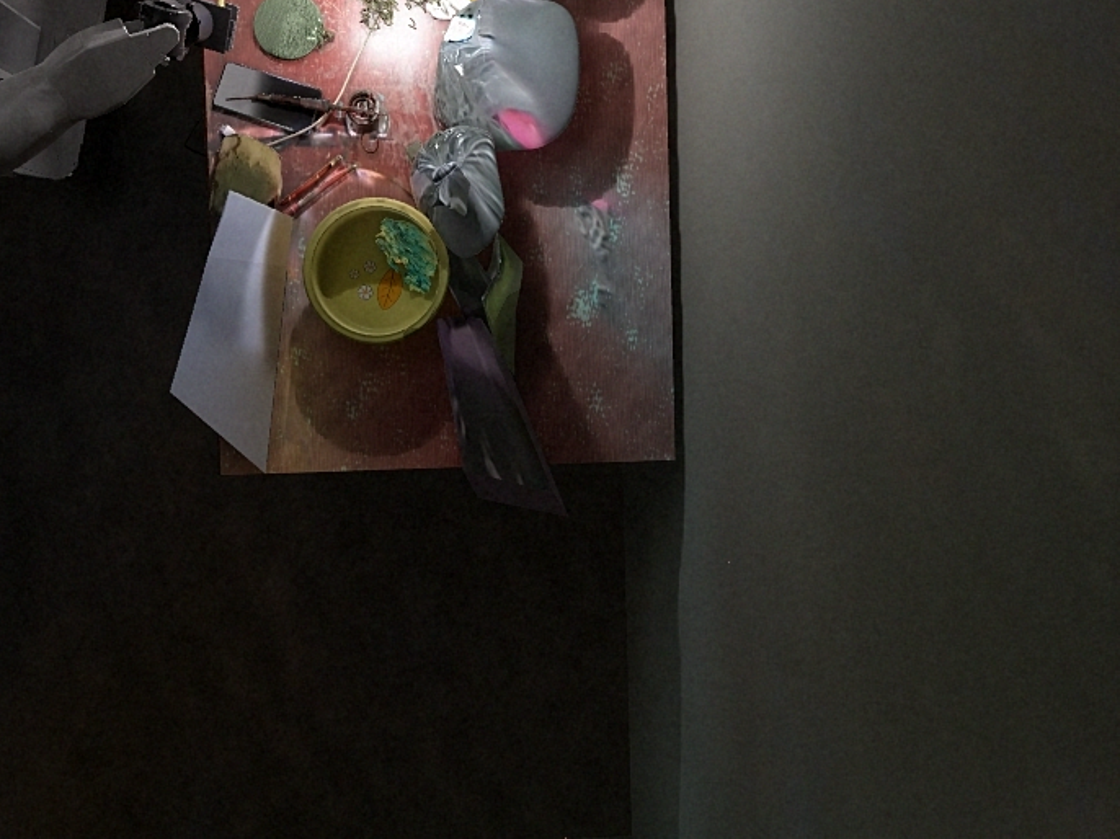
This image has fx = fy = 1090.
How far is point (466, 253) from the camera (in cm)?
172.8
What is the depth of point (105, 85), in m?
1.448
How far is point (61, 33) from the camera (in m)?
2.267
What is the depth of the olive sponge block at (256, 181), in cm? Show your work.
Actual size ≈ 10.9 cm
Edge pixels: (215, 173), (282, 186)
Size in pixels = sqrt((282 - 215)^2 + (186 - 173)^2) = 68 px
Distance from the camera = focal length * actual size / size in pixels = 1090 * 10.9 / 68 = 174.7 cm
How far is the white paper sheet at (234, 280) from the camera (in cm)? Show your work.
Actual size ≈ 38.4 cm
Edge pixels: (218, 432), (243, 196)
Size in pixels = sqrt((243 - 218)^2 + (432 - 196)^2) = 237 px
Distance from the camera = focal length * actual size / size in pixels = 1090 * 38.4 / 237 = 176.6 cm
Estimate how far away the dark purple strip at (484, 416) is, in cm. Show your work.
Actual size ≈ 34.6 cm
Edge pixels: (445, 317), (521, 507)
Size in pixels = sqrt((521 - 445)^2 + (507 - 317)^2) = 205 px
Distance from the camera = focal length * actual size / size in pixels = 1090 * 34.6 / 205 = 184.0 cm
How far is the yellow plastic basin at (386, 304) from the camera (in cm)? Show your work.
Actual size ≈ 23.2 cm
Edge pixels: (375, 197), (375, 344)
Size in pixels = 344 - 197 = 147 px
Distance from the camera = focal length * actual size / size in pixels = 1090 * 23.2 / 147 = 172.0 cm
